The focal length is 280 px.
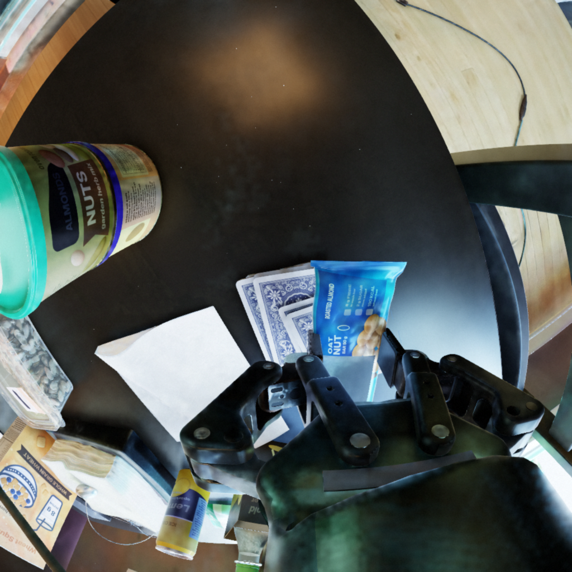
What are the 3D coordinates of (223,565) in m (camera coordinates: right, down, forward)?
(-0.325, 1.446, 0.893)

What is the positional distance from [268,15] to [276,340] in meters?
0.257

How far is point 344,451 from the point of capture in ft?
0.215

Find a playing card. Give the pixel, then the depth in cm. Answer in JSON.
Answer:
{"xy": [299, 305], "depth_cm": 21.2}

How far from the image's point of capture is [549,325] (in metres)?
1.025

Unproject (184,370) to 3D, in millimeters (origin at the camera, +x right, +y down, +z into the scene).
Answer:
(-101, 84, 254)

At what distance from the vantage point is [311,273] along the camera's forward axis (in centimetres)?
20.3

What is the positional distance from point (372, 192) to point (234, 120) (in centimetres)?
11.0

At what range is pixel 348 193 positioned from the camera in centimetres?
18.5

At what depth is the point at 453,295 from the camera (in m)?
0.212

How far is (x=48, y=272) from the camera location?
0.091 meters

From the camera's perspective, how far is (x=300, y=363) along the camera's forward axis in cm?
12.0

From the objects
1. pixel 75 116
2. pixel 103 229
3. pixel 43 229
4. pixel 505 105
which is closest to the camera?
pixel 43 229

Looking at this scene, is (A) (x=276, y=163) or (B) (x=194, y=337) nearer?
(A) (x=276, y=163)

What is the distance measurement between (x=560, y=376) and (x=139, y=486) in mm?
1599

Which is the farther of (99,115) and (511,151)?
(99,115)

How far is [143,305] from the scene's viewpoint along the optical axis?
23.3 cm

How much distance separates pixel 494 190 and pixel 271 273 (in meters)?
0.183
